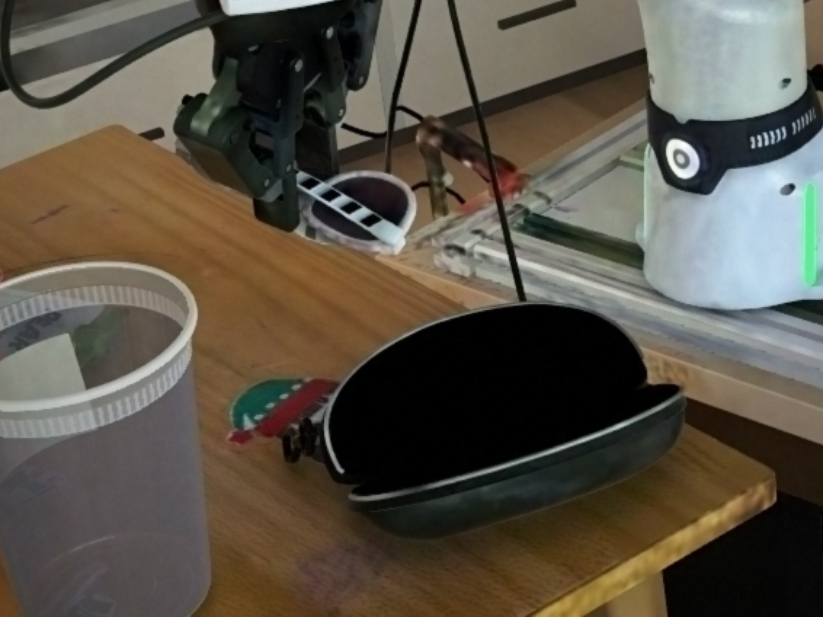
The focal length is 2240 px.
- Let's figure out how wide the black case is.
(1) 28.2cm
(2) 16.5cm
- 2
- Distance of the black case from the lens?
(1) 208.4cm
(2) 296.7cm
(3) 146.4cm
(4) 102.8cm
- 4
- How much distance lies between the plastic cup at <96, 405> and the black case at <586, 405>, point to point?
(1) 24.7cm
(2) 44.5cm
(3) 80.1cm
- 1
